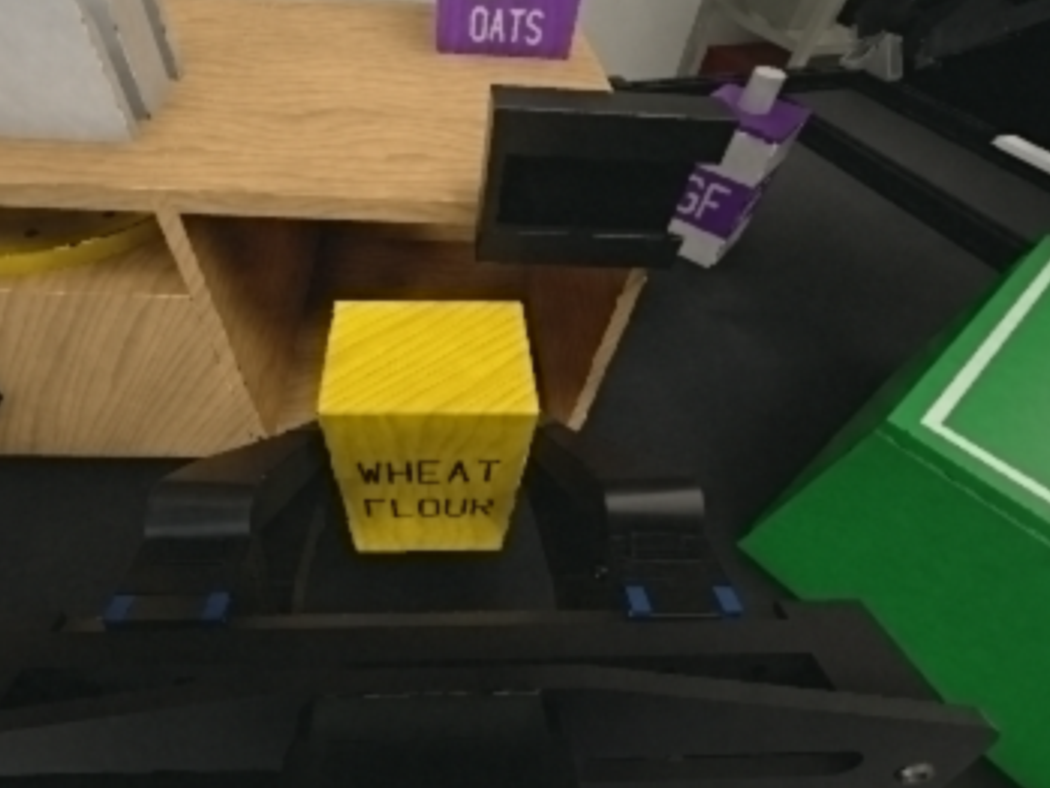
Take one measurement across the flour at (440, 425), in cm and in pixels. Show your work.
Actual size ≈ 4.9 cm
Edge pixels: (322, 425), (534, 425)
Apparent size = 534 − 322 = 212 px
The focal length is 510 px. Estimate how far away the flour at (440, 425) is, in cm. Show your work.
Distance = focal length × actual size ÷ apparent size = 510 × 4.9 ÷ 212 = 11.8 cm
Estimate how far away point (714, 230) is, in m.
0.32
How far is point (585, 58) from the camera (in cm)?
20.5
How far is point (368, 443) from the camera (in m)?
0.12
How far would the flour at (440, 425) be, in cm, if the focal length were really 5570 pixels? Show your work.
Distance = focal length × actual size ÷ apparent size = 5570 × 4.9 ÷ 212 = 128.7 cm
